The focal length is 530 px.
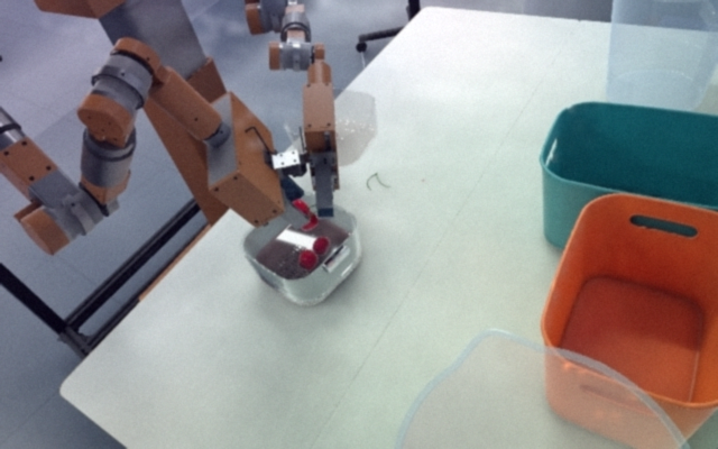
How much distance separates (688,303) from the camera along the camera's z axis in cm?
68.5

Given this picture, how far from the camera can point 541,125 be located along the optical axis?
97.7 centimetres

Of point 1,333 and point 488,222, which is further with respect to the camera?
point 1,333

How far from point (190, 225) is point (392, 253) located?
1516 millimetres

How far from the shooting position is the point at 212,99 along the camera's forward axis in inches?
45.48

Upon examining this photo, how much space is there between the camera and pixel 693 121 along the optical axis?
71.5 cm

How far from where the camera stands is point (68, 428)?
1630mm

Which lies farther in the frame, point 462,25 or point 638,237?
point 462,25

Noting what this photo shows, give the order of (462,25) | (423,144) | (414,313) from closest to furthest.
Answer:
(414,313)
(423,144)
(462,25)

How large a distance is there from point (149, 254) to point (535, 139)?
1485 mm

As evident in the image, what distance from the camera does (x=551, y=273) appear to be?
75.7cm

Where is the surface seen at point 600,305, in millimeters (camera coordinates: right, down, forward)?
(322, 108, 706)

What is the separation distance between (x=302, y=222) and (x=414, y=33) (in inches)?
29.84

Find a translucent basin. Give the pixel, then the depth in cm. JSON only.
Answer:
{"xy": [283, 265], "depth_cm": 82.3}

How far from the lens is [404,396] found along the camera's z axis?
67.4cm

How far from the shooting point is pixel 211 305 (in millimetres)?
835

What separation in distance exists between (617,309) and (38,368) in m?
1.85

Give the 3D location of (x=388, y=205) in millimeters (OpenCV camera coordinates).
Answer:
(51, -32, 910)
